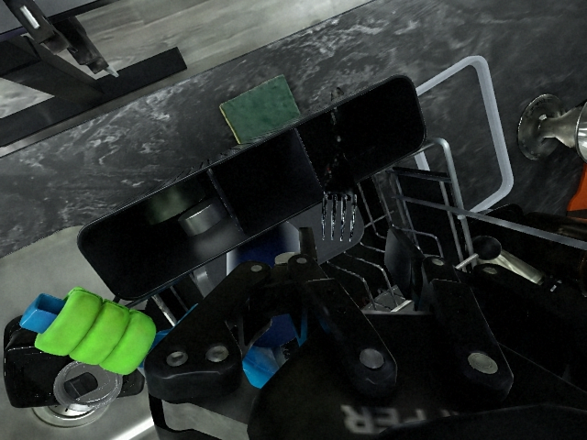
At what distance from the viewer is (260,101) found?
0.335m

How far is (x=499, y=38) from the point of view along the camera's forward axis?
1.386 feet

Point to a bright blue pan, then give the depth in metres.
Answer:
(87, 315), 0.165 metres

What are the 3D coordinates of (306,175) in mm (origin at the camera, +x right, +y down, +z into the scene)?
(11, -35, 240)

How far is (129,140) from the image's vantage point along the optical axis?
32.3 centimetres

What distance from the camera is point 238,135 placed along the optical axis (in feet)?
1.106

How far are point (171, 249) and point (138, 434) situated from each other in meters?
0.484

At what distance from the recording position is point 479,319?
0.279 ft

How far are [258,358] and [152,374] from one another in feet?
0.512

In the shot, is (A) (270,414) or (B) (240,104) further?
(B) (240,104)

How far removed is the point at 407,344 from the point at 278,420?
0.042 m

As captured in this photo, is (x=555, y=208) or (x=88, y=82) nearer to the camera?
(x=555, y=208)

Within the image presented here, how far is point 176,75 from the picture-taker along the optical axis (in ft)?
3.540

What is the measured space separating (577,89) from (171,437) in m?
0.689

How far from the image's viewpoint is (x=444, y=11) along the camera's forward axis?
1.278 feet

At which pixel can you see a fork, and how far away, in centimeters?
(339, 180), 22.5 centimeters

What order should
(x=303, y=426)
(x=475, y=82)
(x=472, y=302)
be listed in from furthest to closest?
(x=475, y=82) → (x=472, y=302) → (x=303, y=426)

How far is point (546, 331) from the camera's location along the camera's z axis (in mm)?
104

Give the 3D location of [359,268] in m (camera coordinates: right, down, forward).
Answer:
(0.095, 0.069, 0.431)
